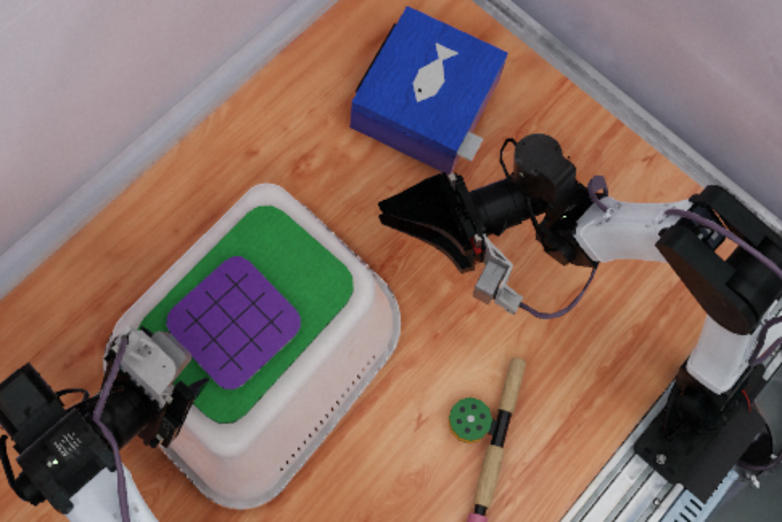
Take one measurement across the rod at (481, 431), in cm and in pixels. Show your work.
Physical size ≈ 7.1 cm
Endpoints: (449, 424), (504, 437)
Apparent size = √((504 - 449)² + (437 - 424)²) = 57 px
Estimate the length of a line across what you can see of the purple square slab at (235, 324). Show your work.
Physical size ≈ 12.1 cm
Endpoints: (198, 283), (269, 360)
Apparent size = √((269 - 198)² + (360 - 283)²) = 105 px
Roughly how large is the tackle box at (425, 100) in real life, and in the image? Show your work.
Physical size ≈ 18.7 cm
Endpoints: (401, 152), (459, 30)
Apparent size = √((459 - 401)² + (152 - 30)²) = 135 px
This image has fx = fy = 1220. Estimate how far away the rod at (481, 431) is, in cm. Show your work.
Distance from the camera = focal length × physical size / apparent size = 1220 × 7.1 / 57 = 152.0 cm
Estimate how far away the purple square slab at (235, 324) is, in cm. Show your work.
Distance from the camera = focal length × physical size / apparent size = 1220 × 12.1 / 105 = 140.6 cm
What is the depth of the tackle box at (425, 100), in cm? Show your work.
Distance from the camera = focal length × physical size / apparent size = 1220 × 18.7 / 135 = 169.0 cm
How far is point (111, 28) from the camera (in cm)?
141.8
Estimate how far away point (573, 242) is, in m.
1.413
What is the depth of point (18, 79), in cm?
133.3
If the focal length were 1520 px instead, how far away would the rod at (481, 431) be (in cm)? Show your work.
Distance from the camera = focal length × physical size / apparent size = 1520 × 7.1 / 57 = 189.3 cm
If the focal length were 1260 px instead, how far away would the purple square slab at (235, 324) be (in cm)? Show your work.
Distance from the camera = focal length × physical size / apparent size = 1260 × 12.1 / 105 = 145.2 cm
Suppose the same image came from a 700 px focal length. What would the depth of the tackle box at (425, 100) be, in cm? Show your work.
Distance from the camera = focal length × physical size / apparent size = 700 × 18.7 / 135 = 97.0 cm
